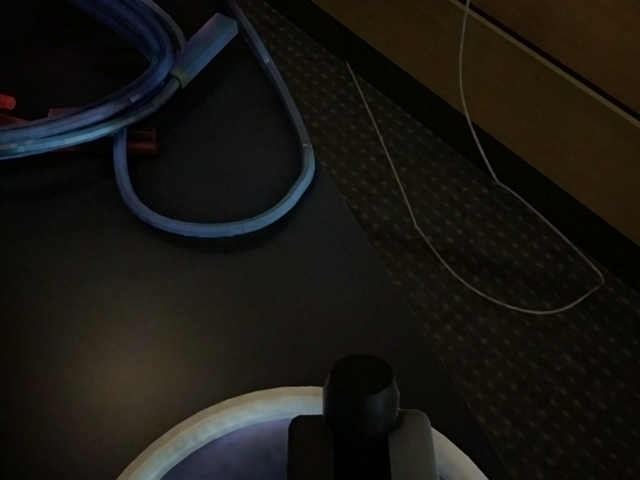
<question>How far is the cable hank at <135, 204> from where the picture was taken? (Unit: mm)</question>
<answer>276</answer>
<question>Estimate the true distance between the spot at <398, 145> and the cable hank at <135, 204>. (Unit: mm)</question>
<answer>954</answer>
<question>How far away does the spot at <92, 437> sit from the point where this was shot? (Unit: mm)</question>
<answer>239</answer>
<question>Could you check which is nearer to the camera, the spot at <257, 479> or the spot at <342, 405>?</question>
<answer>spot at <342, 405></answer>
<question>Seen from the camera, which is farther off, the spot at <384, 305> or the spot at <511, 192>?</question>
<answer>spot at <511, 192></answer>
